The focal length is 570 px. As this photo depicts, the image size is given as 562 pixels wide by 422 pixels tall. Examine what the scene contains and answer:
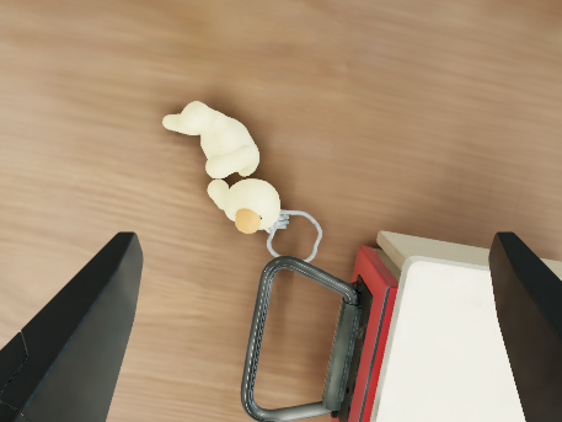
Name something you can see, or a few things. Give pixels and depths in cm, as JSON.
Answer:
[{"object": "yellow plush duck", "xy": [212, 124], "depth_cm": 33.9}]

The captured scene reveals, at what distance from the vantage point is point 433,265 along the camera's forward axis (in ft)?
0.918

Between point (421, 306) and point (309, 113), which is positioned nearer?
point (421, 306)

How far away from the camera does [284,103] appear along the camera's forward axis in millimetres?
362

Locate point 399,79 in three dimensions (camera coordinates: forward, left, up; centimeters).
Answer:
(36.2, -7.6, 8.5)

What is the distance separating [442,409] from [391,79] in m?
0.198

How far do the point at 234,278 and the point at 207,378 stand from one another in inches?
2.79

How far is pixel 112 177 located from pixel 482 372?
0.244m

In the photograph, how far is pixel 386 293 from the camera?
0.298 m

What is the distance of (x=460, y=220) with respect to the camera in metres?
0.381

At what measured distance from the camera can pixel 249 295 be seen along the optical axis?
15.12 inches

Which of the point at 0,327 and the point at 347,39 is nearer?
the point at 347,39

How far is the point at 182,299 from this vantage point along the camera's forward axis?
38.3cm

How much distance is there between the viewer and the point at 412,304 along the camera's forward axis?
0.928 ft

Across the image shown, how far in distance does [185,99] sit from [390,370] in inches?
7.91

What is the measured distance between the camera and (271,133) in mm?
365

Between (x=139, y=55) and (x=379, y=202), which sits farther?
(x=379, y=202)

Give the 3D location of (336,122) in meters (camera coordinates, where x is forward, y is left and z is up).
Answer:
(0.365, -0.036, 0.057)
